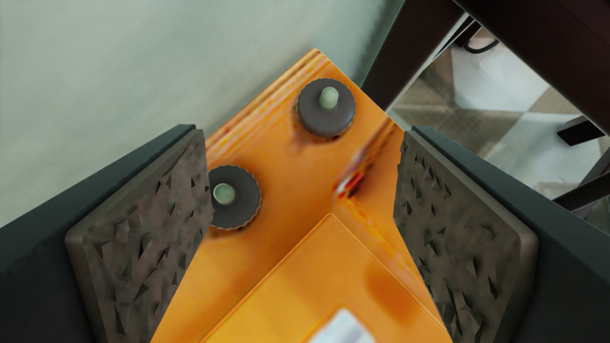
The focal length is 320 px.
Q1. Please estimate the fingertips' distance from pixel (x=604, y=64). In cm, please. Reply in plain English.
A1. approx 16.9 cm

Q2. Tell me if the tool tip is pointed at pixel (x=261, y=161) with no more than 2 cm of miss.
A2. no

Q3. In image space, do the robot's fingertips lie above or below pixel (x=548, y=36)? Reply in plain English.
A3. The robot's fingertips appear below pixel (x=548, y=36) in the image.

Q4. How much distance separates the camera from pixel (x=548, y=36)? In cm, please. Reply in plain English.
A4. 16.2 cm from the camera.

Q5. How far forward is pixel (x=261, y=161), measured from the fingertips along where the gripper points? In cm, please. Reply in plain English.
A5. 10.1 cm ahead.

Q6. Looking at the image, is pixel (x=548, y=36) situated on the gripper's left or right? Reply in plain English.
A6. For pixel (x=548, y=36), it's right.

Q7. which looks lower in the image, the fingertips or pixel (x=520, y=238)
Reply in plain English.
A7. Pixel (x=520, y=238) is lower in the image.

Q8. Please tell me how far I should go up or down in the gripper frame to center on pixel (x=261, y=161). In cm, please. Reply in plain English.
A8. Move the gripper 3.4 cm down.

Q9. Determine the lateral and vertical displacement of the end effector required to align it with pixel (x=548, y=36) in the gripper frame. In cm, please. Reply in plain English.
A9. Move the gripper 12.4 cm right and 3.3 cm up.

